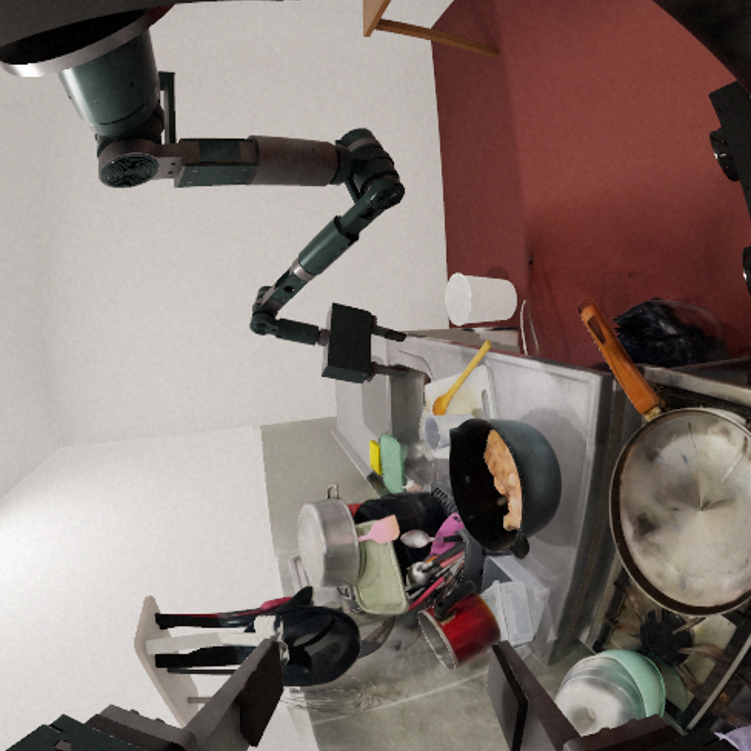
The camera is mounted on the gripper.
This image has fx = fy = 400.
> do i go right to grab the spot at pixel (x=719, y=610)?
yes
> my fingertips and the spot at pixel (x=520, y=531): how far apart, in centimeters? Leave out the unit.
43.4
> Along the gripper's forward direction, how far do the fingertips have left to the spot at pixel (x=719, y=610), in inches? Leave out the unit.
7.9
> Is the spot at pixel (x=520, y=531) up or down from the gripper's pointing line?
down
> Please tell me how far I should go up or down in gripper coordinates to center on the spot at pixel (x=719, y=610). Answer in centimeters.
down: 12.3
